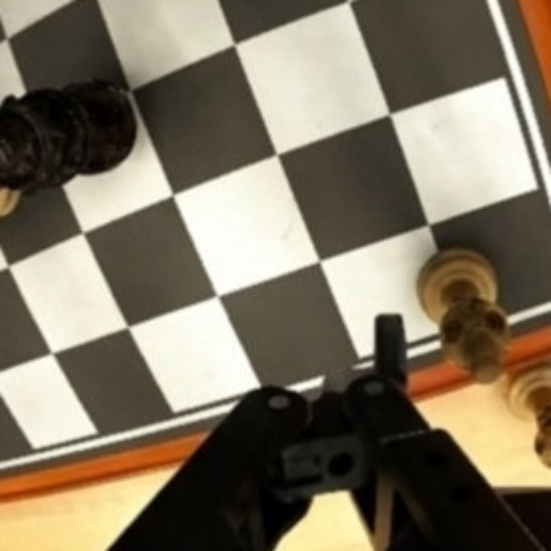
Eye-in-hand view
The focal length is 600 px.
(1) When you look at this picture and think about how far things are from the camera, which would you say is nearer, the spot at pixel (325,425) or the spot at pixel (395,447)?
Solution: spot at pixel (395,447)
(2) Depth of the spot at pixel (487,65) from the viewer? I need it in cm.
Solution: 17.5
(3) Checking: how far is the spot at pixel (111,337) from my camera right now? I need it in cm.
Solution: 22.9
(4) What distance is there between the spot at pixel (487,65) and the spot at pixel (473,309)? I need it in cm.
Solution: 8.1
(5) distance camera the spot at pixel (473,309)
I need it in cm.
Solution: 15.7
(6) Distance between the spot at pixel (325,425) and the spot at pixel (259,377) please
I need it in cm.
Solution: 11.4
